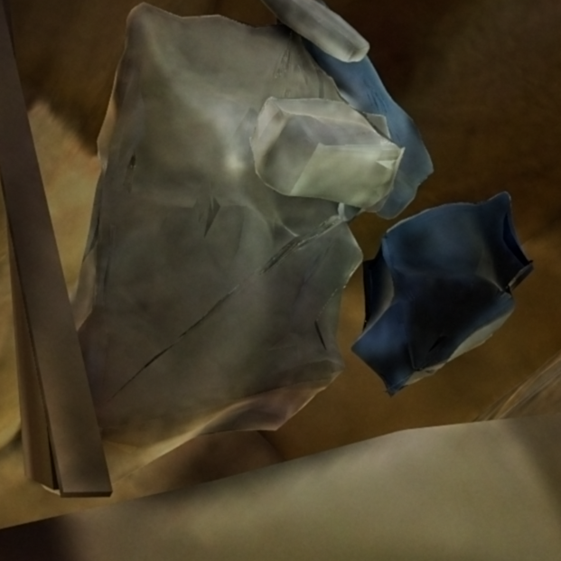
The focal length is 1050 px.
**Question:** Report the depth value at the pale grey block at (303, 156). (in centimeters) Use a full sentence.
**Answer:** Measured from the camera, the pale grey block at (303, 156) is 19.2 centimeters away.

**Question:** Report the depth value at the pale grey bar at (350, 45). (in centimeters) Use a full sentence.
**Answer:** Measured from the camera, the pale grey bar at (350, 45) is 23.7 centimeters away.

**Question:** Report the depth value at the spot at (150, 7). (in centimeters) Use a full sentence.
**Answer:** Measured from the camera, the spot at (150, 7) is 22.6 centimeters away.

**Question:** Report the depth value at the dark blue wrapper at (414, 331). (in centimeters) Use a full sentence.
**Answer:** Measured from the camera, the dark blue wrapper at (414, 331) is 20.6 centimeters away.

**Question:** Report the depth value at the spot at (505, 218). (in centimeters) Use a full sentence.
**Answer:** Measured from the camera, the spot at (505, 218) is 24.9 centimeters away.

